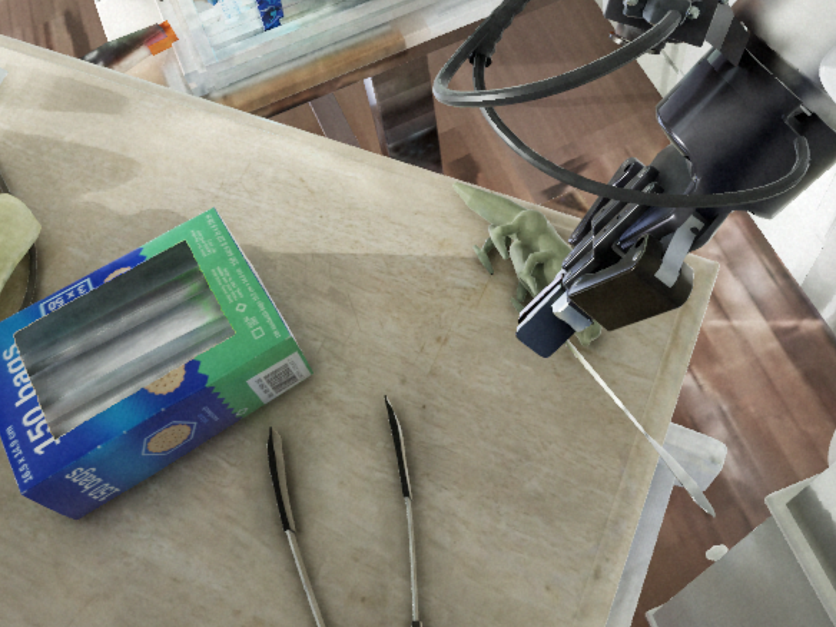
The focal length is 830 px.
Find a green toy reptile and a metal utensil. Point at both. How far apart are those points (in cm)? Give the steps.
Green toy reptile: pixel (548, 252), depth ≈ 62.0 cm
Metal utensil: pixel (705, 504), depth ≈ 45.4 cm
Gap across the image ≈ 14.8 cm
Depth gap = 62.0 − 45.4 = 16.6 cm
Total distance = √(gap across the image² + depth gap²) = √(14.8² + 16.6²) = 22.2 cm
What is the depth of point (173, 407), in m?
0.546
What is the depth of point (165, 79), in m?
0.954
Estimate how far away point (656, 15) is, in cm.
26.6
